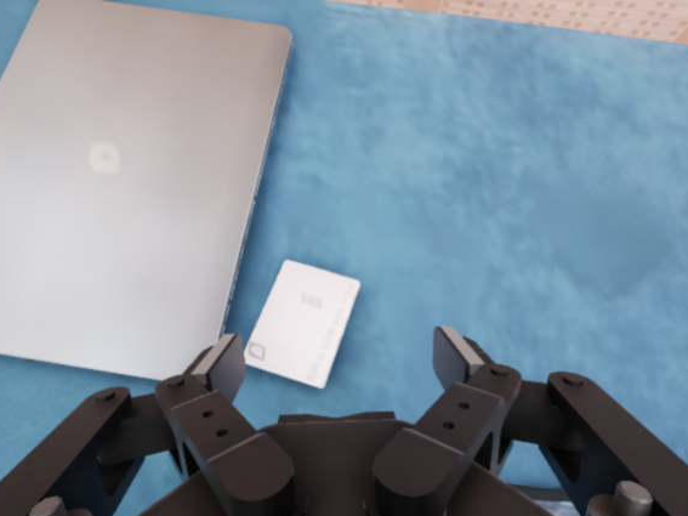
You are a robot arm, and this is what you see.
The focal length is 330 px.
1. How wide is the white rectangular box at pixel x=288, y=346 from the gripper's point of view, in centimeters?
5.4
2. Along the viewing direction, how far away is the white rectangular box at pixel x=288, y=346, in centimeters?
21.0
